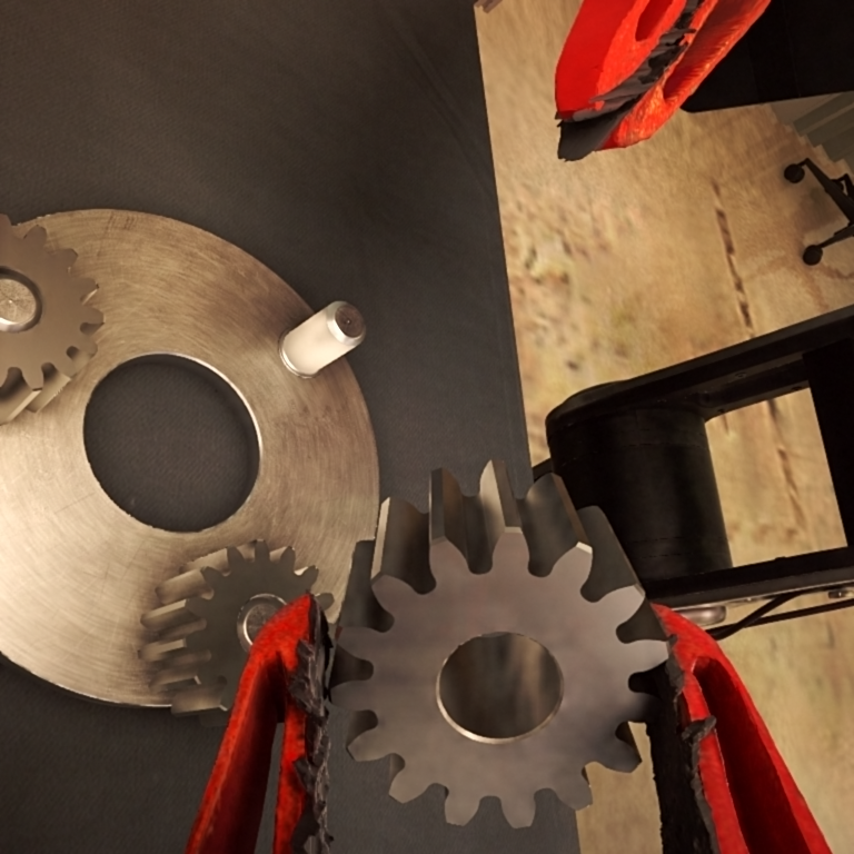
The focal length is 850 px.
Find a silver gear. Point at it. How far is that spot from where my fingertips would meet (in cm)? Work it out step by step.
Where the fingertips would meet: pixel (489, 638), depth ≈ 11.7 cm
Silver gear: pixel (440, 568), depth ≈ 9.9 cm
Ahead = object depth - fingertip depth = 9.9 - 11.7 = -1.8 cm
Right of the fingertips ≈ -0.7 cm
Down from the fingertips ≈ -1.3 cm
Straight-line distance = sqrt(ahead^2 + right^2 + down^2) = sqrt((-1.8)^2 + (-0.7)^2 + (-1.3)^2) = 2.3 cm
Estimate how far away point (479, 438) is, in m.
0.322
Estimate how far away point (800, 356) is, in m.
0.555
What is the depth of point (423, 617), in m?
0.101
